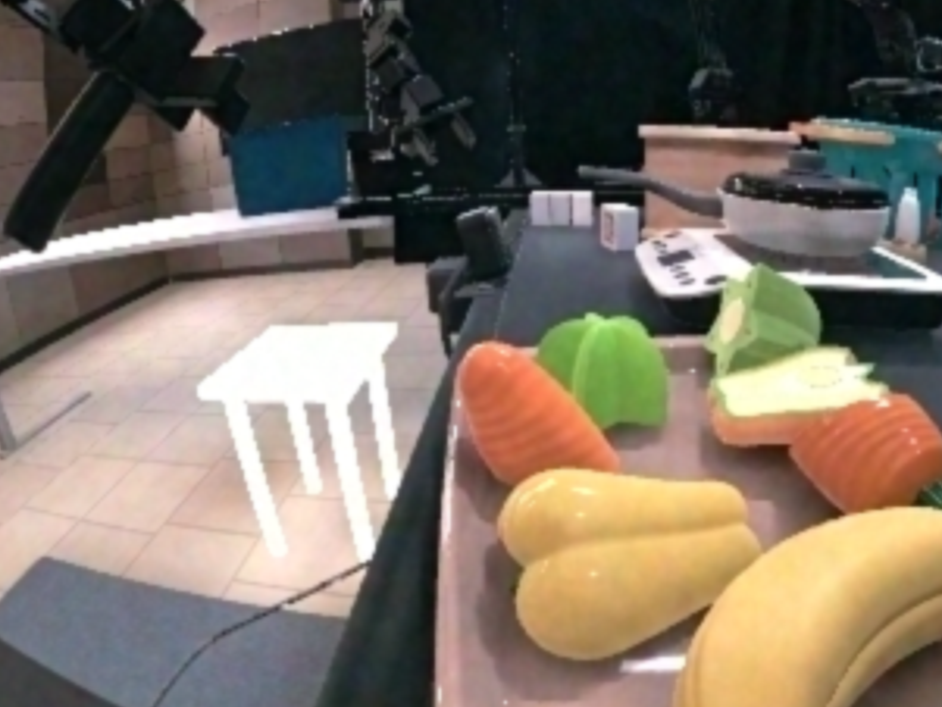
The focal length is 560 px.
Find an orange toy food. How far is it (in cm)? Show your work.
Pixel: (536, 414)
Endpoints: (488, 466), (562, 391)
Size in the image = sqrt((562 - 488)^2 + (466 - 391)^2) = 105 px
Actual size ≈ 2.9 cm
Distance = focal length * actual size / size in the image = 560 * 2.9 / 105 = 15.5 cm
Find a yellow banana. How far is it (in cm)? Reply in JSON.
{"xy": [749, 652], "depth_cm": 6.4}
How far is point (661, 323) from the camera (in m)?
0.286
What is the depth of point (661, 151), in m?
0.475
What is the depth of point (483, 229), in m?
0.359
